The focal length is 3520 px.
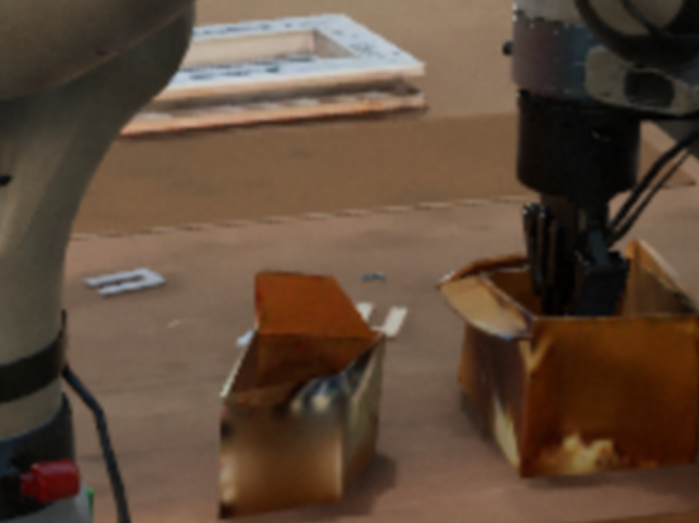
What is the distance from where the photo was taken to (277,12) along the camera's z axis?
312.3 cm

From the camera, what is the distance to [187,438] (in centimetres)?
216.8

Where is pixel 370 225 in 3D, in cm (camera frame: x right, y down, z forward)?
(1.5, -2.6, 256.1)

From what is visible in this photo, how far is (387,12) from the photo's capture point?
123.01 inches

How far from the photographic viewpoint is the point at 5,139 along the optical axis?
5.408 ft

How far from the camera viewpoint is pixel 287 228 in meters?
2.553

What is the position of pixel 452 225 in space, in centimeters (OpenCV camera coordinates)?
(7.5, -2.6, 256.2)

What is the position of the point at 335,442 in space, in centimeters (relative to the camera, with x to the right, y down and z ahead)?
(-0.8, 10.6, 206.2)

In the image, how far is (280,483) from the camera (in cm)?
205.6

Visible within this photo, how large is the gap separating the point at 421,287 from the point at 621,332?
0.348m

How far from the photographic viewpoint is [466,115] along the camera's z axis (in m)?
2.825

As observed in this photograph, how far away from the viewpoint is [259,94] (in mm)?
2798

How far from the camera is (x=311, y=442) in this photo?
205.5cm
